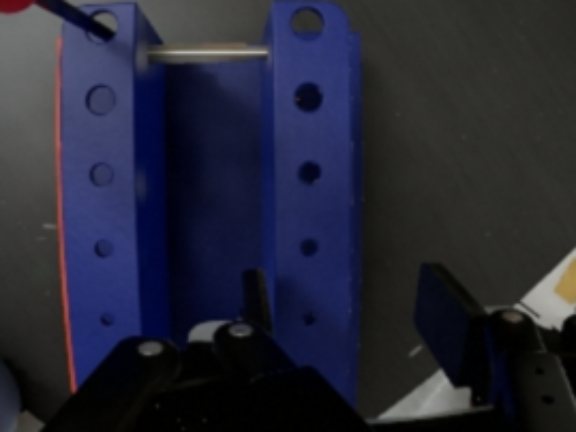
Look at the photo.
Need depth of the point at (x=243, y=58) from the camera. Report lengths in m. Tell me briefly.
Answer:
0.183 metres from the camera.
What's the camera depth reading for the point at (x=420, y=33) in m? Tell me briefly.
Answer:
The point at (x=420, y=33) sits about 0.243 metres away.
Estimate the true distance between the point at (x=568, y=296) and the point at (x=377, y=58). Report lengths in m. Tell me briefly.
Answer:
0.879 metres or so.
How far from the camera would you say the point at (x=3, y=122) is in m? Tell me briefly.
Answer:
That's 0.229 metres.
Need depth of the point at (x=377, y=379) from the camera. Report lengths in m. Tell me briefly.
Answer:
It's 0.262 metres away.
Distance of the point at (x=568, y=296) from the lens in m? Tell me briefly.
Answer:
Looks like 0.941 metres.
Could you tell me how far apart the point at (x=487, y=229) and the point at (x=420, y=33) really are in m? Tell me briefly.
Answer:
Just about 0.099 metres.
